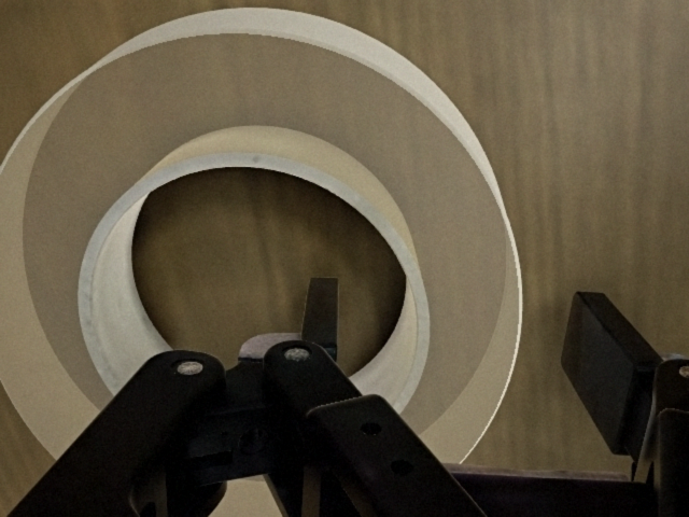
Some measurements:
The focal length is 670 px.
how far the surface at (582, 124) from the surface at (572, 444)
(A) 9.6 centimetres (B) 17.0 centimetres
(A)
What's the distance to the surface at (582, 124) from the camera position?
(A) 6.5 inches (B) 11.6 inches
(A)
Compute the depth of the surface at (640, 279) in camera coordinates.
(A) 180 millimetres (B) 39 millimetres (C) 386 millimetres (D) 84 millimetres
(A)
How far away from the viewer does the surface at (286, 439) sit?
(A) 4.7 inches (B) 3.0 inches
(A)
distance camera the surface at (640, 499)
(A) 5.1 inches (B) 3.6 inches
(B)
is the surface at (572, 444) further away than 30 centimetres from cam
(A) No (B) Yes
(A)
